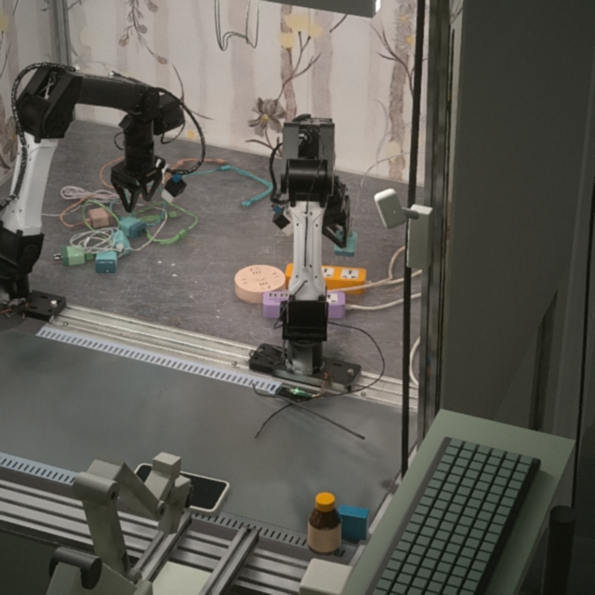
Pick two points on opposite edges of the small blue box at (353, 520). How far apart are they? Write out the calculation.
Real size ~ 5.2 cm
Opposite edges: (353, 506), (353, 538)
Size in the image = 538 - 506 = 32 px
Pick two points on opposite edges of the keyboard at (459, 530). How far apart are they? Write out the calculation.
Real size ~ 14.4 cm
Opposite edges: (407, 507), (504, 550)
Size in the image = sqrt((504 - 407)**2 + (550 - 507)**2) = 106 px
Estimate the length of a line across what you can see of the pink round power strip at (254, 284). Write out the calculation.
Real size ~ 9.8 cm
Opposite edges: (235, 284), (285, 284)
Size in the image = 285 - 235 = 50 px
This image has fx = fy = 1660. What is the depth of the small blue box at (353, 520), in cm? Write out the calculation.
Distance from the camera = focal length * real size / size in the image = 1660 * 5.2 / 32 = 269.8 cm
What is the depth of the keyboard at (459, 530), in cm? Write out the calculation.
Distance from the camera = focal length * real size / size in the image = 1660 * 14.4 / 106 = 225.5 cm
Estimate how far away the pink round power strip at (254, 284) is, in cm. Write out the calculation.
Distance from the camera = focal length * real size / size in the image = 1660 * 9.8 / 50 = 325.4 cm
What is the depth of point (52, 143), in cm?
312.2
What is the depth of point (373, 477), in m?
2.806
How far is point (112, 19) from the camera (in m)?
3.799
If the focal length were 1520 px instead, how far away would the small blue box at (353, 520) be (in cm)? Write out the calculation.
Distance from the camera = focal length * real size / size in the image = 1520 * 5.2 / 32 = 247.0 cm
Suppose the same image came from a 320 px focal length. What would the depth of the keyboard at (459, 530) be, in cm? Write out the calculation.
Distance from the camera = focal length * real size / size in the image = 320 * 14.4 / 106 = 43.5 cm
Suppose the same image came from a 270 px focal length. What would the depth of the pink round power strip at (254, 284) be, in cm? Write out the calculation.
Distance from the camera = focal length * real size / size in the image = 270 * 9.8 / 50 = 52.9 cm
